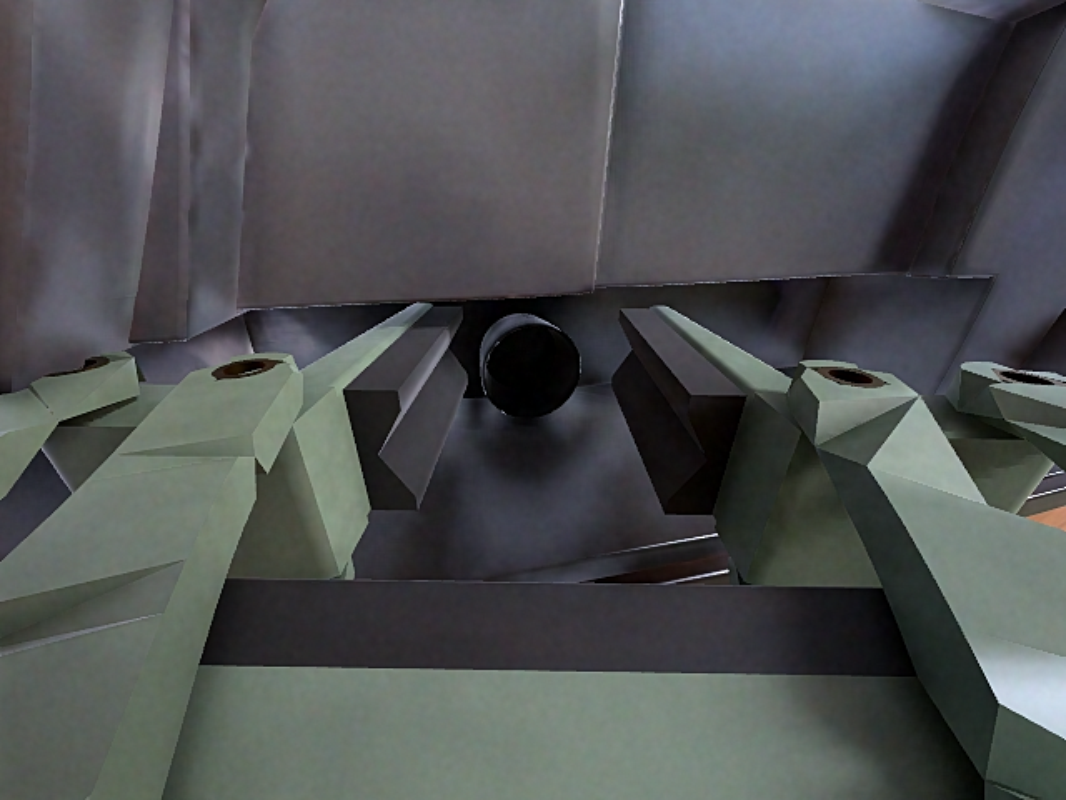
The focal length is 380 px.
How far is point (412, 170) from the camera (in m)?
0.062
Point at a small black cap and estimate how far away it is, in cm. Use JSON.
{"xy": [537, 387], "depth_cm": 12.4}
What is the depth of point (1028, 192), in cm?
9.1
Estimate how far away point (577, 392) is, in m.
0.133
